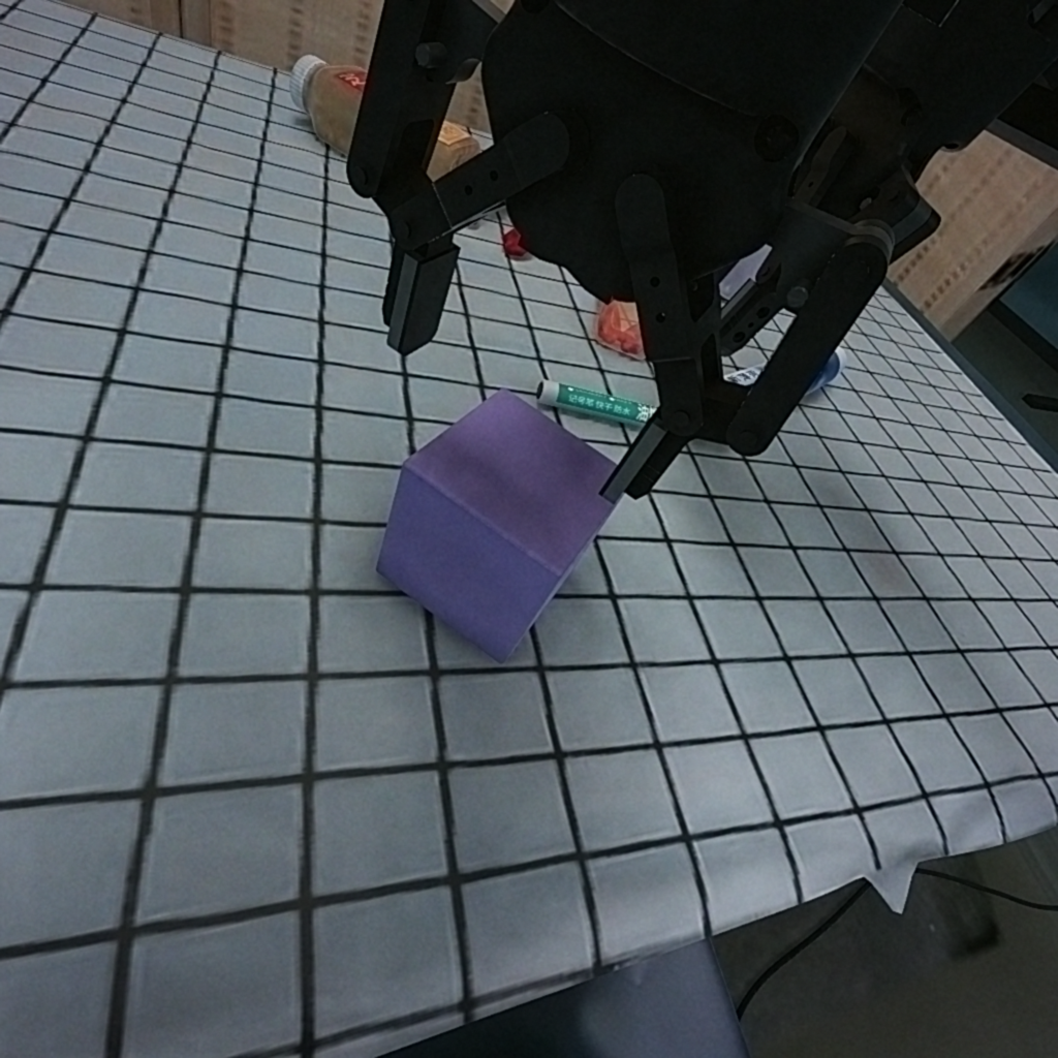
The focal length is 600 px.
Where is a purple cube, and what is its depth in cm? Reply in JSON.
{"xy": [495, 484], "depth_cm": 22.2}
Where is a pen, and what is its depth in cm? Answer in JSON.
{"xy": [555, 392], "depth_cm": 37.4}
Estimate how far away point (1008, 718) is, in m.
0.35
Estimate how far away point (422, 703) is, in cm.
23.6
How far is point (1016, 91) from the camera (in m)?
0.24
